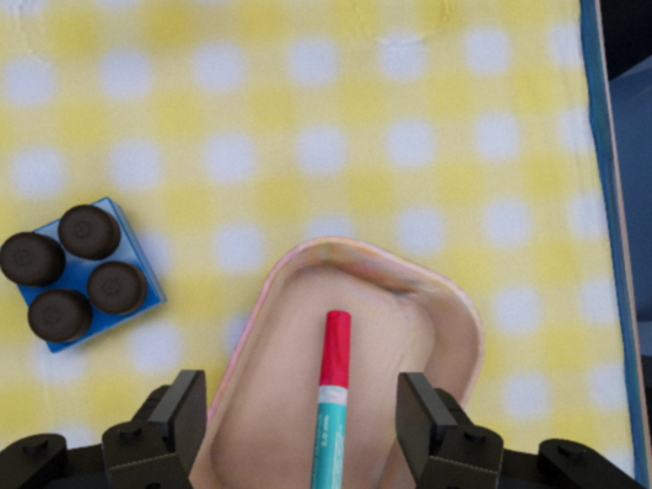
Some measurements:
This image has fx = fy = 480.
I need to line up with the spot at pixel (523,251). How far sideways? 5.5 inches to the right
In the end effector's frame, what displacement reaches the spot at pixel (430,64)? 3.1 inches to the right, 5.5 inches up, 7.1 inches forward
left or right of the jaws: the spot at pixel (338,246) right
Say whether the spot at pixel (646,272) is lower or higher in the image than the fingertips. higher
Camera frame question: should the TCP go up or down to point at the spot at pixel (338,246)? up
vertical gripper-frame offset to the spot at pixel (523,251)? 1.0 inches up
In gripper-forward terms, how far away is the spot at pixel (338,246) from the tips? 4.0 inches
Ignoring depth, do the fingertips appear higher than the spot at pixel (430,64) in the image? no
